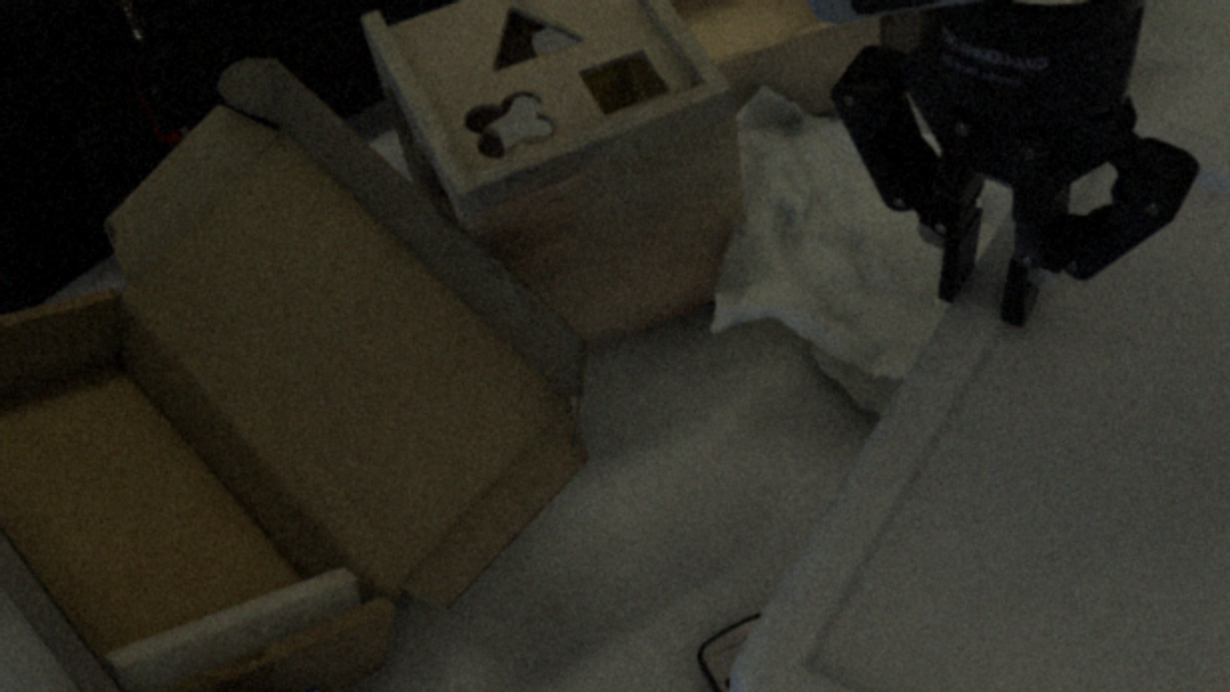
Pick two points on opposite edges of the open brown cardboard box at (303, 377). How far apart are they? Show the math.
Physical span ≈ 26.2 cm
Edge pixels: (51, 653), (450, 218)
Apparent span = sqrt((450 - 51)^2 + (653 - 218)^2) = 590 px
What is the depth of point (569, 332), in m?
0.73
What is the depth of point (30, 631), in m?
0.79
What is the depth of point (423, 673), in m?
0.76
